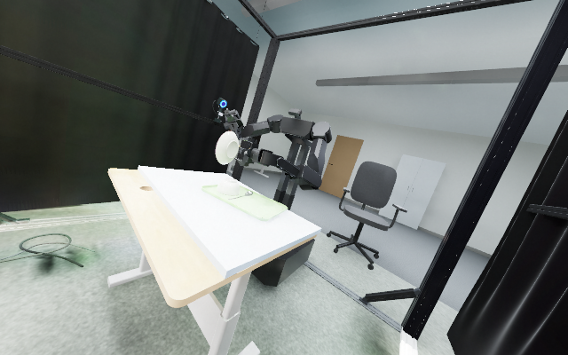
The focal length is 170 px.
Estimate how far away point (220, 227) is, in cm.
52.3
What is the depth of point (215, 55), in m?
1.898
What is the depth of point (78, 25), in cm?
111.2
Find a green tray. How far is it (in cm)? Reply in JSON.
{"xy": [268, 207], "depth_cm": 82.4}
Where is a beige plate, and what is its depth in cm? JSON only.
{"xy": [222, 154], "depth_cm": 83.5}
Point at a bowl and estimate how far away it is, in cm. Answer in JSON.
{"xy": [226, 185], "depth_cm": 80.9}
